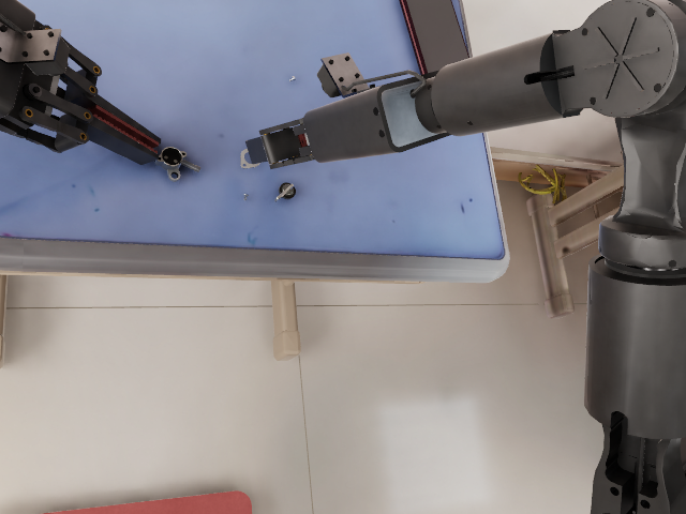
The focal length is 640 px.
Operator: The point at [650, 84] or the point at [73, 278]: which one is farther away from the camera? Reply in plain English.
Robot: Between the point at [650, 84] and the point at [73, 278], the object deeper in the scene is the point at [73, 278].
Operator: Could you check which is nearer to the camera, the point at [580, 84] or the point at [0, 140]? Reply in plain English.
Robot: Of the point at [580, 84] and the point at [0, 140], the camera is closer to the point at [580, 84].
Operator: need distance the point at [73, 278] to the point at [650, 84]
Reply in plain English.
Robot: The actual distance between the point at [73, 278] and the point at [650, 84] is close to 1.171 m.
